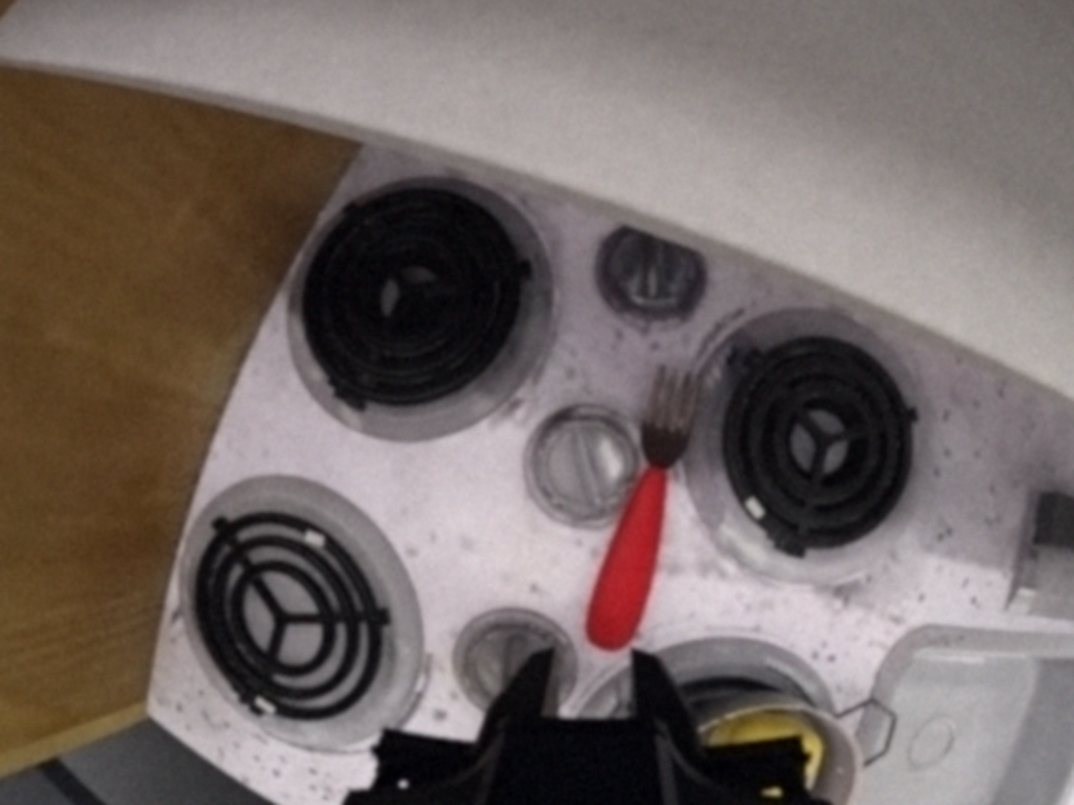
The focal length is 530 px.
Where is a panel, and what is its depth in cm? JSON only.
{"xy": [140, 706], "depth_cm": 15.3}
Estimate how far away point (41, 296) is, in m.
0.097
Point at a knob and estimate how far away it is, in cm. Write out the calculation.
Location: (596, 443)
Endpoints: (553, 520), (609, 408)
Apparent span = √((609 − 553)² + (520 − 408)²) = 125 px
Real span ≈ 5.4 cm
Depth = focal length × real span ÷ apparent span = 530 × 5.4 ÷ 125 = 22.9 cm
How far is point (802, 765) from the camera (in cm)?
8.7
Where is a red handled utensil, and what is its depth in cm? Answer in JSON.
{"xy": [624, 567], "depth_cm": 20.2}
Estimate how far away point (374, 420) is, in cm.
21.7
